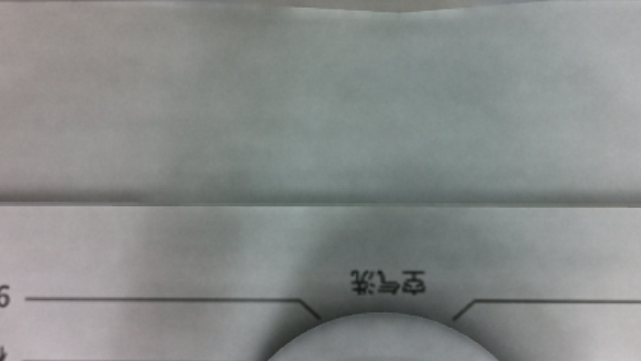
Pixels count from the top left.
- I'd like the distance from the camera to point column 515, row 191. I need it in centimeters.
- 10.8 centimeters.
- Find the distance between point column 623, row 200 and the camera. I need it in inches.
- 4.2 inches.
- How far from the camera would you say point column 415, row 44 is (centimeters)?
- 11.3 centimeters.
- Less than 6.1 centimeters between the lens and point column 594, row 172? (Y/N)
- N.
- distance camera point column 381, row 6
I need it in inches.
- 4.5 inches.
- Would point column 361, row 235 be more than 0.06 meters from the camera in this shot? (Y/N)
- Y.
